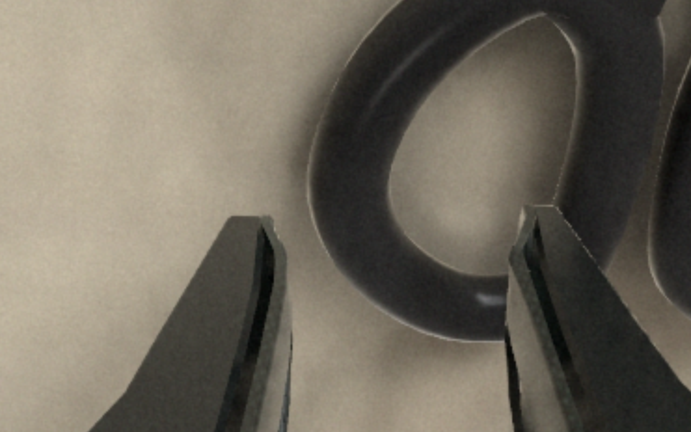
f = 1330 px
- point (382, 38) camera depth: 5.1 inches
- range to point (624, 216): 5.8 inches
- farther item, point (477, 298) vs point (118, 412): point (477, 298)
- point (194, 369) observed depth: 4.1 inches
